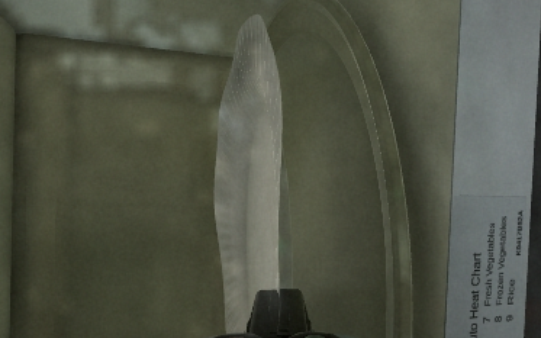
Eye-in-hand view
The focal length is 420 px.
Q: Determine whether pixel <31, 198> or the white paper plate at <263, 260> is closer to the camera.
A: The white paper plate at <263, 260>.
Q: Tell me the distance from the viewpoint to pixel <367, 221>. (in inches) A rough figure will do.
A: 6 in.
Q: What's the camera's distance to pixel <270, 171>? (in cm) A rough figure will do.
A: 19 cm.
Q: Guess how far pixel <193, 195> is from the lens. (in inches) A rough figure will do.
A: 16 in.
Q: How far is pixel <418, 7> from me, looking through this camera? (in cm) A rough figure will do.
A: 14 cm.
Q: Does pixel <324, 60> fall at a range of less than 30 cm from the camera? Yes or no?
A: Yes.
